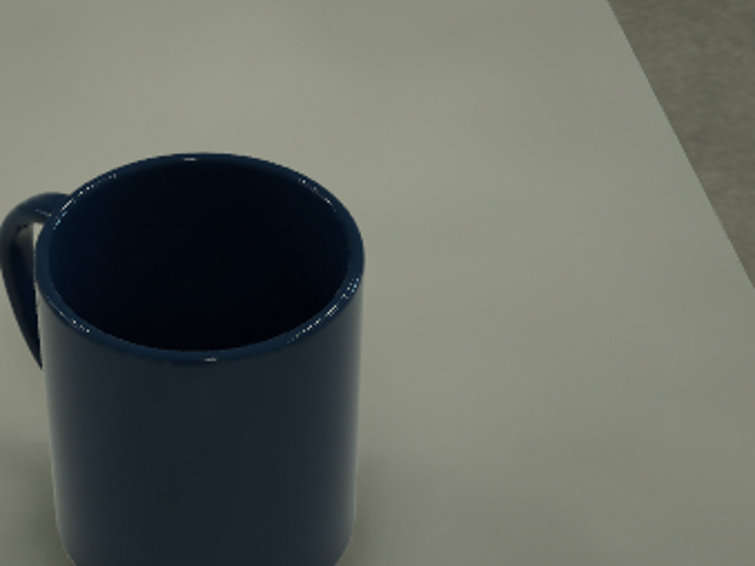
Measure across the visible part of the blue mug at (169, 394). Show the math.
Real span ~ 7.9 cm
Edges: (47, 422), (360, 352)
Span in the image = sqrt((360 - 47)**2 + (422 - 352)**2) = 321 px
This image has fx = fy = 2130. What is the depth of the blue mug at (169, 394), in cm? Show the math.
Depth = focal length * real span / span in the image = 2130 * 7.9 / 321 = 52.4 cm
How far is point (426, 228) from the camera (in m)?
0.67
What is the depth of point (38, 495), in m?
0.58
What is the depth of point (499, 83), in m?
0.72
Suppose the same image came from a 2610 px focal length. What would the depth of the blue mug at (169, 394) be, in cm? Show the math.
Depth = focal length * real span / span in the image = 2610 * 7.9 / 321 = 64.2 cm
